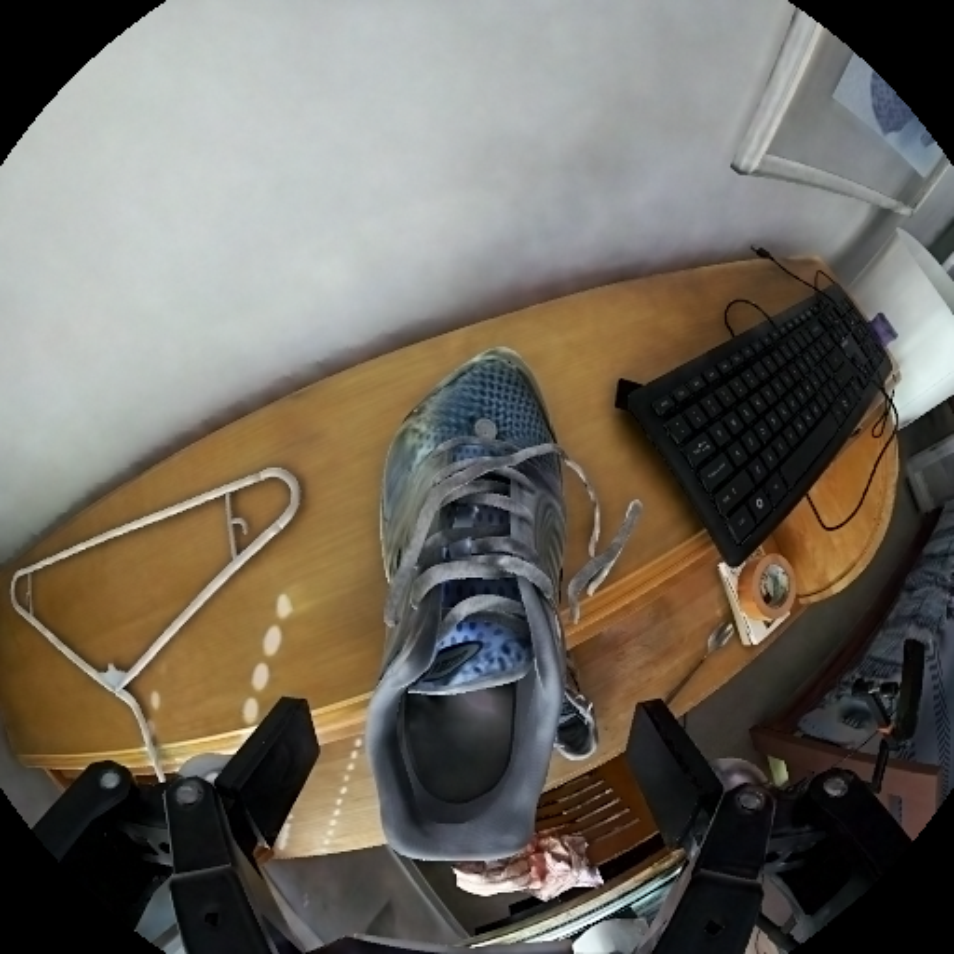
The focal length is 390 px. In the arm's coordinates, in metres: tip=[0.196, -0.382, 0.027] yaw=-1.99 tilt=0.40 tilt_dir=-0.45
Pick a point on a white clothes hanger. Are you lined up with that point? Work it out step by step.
White clothes hanger: at (118, 682)
Spot straight below the gripper: (471, 664)
Error right in the image: about -0.273 m
Error up in the image: about -0.059 m
Image right, in the arm's axes = (cos(yaw), sin(yaw)) = (cos(-1.99), sin(-1.99)) = (-0.407, -0.913)
Image up, in the arm's axes = (-sin(yaw), cos(yaw)) = (0.913, -0.407)
Move = error right * image right + error up * image up = -0.273 * (-0.407, -0.913) + (-0.059) * (0.913, -0.407) = (0.057, 0.273) m
Target = tip + move = (0.196, -0.382) + (0.057, 0.273) = (0.253, -0.109) m
Length of the move = sqrt(0.057^2 + 0.273^2) = 0.279 m
Lined up (within 0.02 m)? 0.279 >= 0.02, so no
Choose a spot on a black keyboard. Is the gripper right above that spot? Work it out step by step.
Black keyboard: at (749, 440)
Spot straight below the gripper: (471, 664)
Error right in the image: about 0.198 m
Error up in the image: about 0.132 m
Image right, in the arm's axes = (cos(yaw), sin(yaw)) = (cos(-1.99), sin(-1.99)) = (-0.407, -0.913)
Image up, in the arm's axes = (-sin(yaw), cos(yaw)) = (0.913, -0.407)
Move = error right * image right + error up * image up = 0.198 * (-0.407, -0.913) + 0.132 * (0.913, -0.407) = (0.040, -0.234) m
Target = tip + move = (0.196, -0.382) + (0.040, -0.234) = (0.236, -0.616) m
Length of the move = sqrt(0.040^2 + (-0.234)^2) = 0.237 m
Lined up (within 0.02 m)? 0.237 >= 0.02, so no
